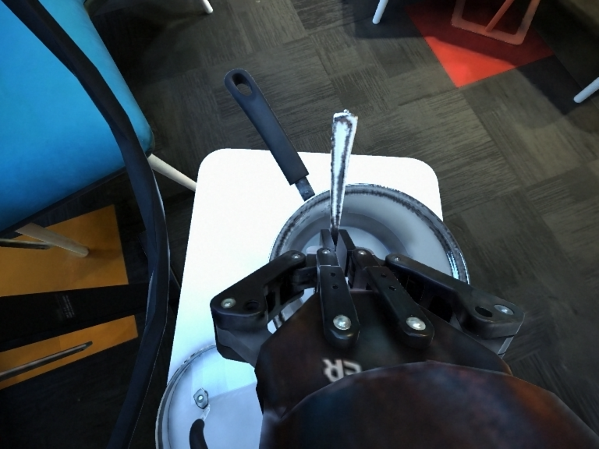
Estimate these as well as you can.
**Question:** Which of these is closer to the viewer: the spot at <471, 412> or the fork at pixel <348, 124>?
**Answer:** the spot at <471, 412>

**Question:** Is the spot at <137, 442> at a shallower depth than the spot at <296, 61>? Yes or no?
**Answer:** yes

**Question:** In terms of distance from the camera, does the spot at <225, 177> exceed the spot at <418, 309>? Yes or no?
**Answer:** yes

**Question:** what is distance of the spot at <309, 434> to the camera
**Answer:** around 3.6 centimeters

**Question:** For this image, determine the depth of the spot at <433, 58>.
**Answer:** around 112.1 centimeters

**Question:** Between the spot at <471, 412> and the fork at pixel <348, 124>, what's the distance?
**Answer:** around 14.3 centimeters

